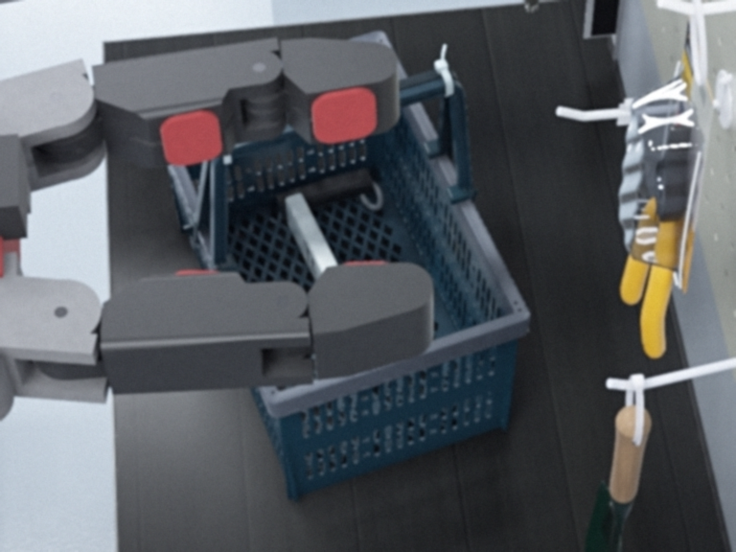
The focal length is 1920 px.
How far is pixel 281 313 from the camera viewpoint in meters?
0.818

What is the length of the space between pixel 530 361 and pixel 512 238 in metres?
0.120

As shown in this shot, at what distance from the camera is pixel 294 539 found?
1.417 meters

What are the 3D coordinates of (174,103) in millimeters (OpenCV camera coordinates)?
(-89, -80, 887)

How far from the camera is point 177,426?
147.5 cm

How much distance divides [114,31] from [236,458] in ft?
4.220

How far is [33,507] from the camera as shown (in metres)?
2.208

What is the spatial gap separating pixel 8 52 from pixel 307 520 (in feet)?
4.448

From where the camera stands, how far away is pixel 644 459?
1448mm

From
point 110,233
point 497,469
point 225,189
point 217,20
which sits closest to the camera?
point 225,189

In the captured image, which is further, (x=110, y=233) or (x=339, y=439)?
(x=110, y=233)

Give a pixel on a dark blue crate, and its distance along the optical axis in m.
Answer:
(429,226), 1.497 m

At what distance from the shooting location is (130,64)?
90.1 cm

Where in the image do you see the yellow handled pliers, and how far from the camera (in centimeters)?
(674, 189), 86.0 centimeters

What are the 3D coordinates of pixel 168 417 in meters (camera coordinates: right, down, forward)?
(-0.154, 0.109, 1.480)

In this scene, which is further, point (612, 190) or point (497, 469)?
point (612, 190)

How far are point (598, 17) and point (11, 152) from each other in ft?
2.895

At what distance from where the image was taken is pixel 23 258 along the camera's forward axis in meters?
2.412

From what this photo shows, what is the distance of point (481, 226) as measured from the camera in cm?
138.1
